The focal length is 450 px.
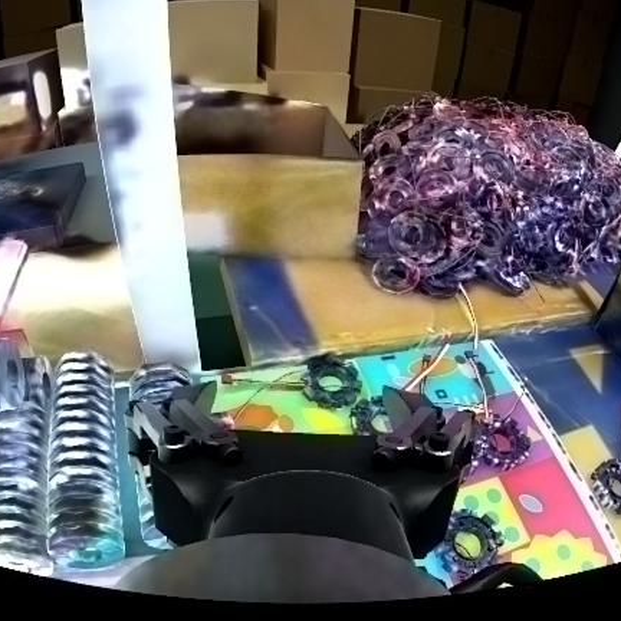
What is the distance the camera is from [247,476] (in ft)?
0.378

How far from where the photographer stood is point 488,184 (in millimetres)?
570

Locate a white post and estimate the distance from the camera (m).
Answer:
[143, 207], 0.334 m

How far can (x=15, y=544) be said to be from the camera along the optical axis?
24.1 cm

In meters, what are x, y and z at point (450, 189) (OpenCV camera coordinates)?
(0.182, -0.158, 0.555)

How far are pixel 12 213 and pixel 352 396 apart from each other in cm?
63.4

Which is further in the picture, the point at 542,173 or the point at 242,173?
the point at 542,173

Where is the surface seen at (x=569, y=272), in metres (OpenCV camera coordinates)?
(0.412, -0.066, 0.638)

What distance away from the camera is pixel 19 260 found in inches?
22.49

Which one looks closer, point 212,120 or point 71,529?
point 71,529

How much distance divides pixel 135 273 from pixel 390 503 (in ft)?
1.079

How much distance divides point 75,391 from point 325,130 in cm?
63.7

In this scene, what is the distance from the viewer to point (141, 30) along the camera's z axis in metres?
0.248

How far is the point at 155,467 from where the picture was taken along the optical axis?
0.379 feet

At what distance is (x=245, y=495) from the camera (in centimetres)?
9.3

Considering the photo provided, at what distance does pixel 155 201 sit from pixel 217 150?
0.504m

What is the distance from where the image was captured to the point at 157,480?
0.116 meters

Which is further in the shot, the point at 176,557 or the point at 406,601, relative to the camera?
the point at 176,557
